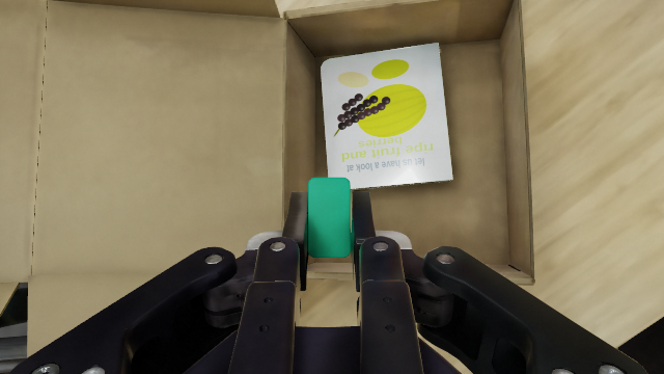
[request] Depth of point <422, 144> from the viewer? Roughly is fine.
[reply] ~31 cm.
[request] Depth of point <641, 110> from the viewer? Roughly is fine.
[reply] ~30 cm.
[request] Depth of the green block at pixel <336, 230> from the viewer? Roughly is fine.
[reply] ~15 cm.
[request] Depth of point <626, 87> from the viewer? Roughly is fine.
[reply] ~30 cm.
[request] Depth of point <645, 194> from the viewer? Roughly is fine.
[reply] ~29 cm.
